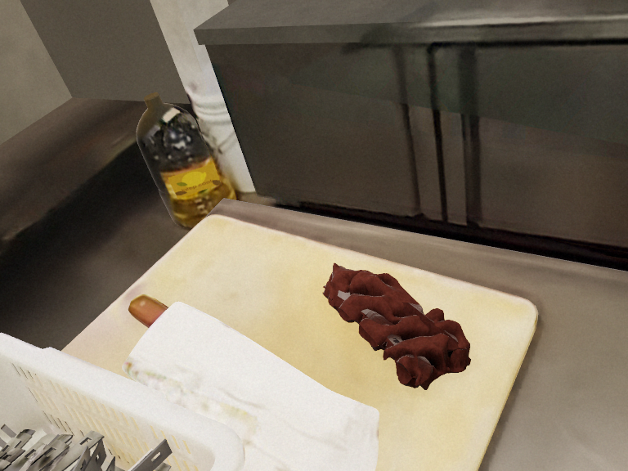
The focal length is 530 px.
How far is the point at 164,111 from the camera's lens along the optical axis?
1883mm

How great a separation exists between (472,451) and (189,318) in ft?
0.984

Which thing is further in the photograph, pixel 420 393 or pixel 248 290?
pixel 248 290

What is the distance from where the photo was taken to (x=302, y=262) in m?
0.631

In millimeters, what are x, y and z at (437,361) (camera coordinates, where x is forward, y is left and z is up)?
(471, -109, -112)

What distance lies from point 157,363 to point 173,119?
1506 mm

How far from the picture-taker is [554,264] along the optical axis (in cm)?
57.6

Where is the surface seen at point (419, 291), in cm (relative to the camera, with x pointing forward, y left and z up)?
(56.0, -11.2, -5.9)

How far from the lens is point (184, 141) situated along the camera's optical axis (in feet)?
6.246

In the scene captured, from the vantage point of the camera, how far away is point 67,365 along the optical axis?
44.9 centimetres

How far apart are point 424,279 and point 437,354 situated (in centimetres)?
12.1

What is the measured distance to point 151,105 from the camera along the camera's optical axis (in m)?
1.873

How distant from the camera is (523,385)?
47.7cm

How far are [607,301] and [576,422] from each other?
5.64 inches

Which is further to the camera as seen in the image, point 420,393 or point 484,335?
point 484,335

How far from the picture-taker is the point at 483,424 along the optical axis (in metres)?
0.437

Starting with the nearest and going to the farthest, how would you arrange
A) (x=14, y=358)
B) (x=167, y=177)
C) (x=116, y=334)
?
(x=14, y=358) < (x=116, y=334) < (x=167, y=177)
